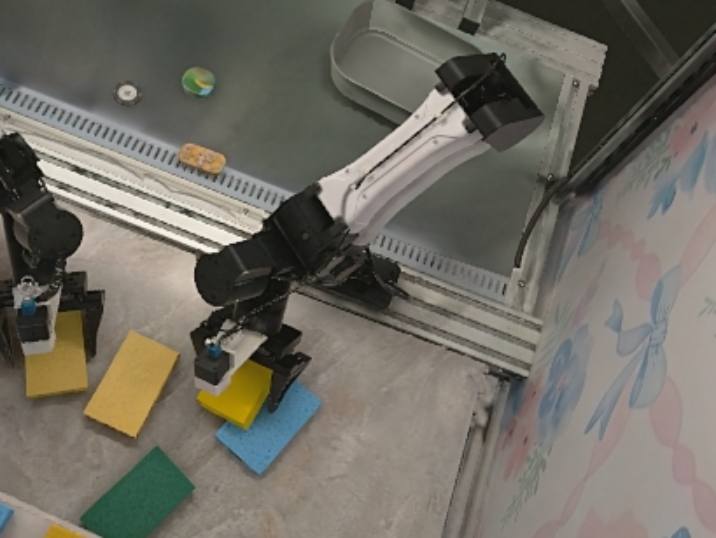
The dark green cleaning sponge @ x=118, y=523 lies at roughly 883 millimetres from the camera.
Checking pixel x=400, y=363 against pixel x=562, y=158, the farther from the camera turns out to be pixel x=562, y=158.
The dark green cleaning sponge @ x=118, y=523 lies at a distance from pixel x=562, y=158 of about 815 millimetres.
